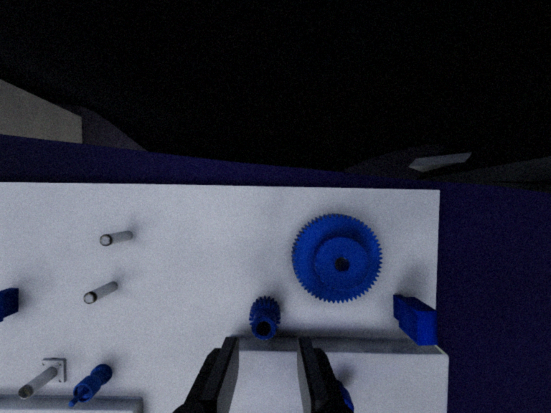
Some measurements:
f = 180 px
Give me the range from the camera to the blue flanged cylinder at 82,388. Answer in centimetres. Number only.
12.4
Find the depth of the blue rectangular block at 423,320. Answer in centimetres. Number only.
11.1
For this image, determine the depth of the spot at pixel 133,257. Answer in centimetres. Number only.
13.7
